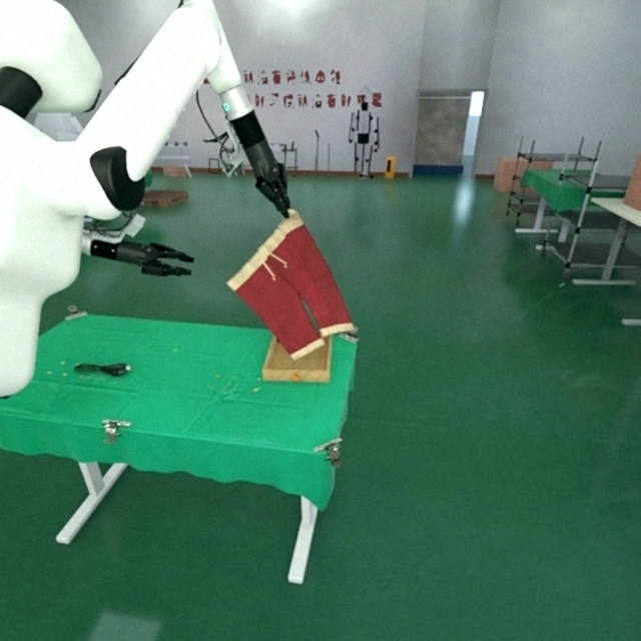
Quick sanity check: the point at column 623, row 574 more than 1 metre out from the camera? (Y/N)
Y
Give me the depth of the short trousers near column 282, row 310.
roughly 1.25 metres
Is the point at column 77, row 459 more than 2 metres from where the picture was taken? (Y/N)
N
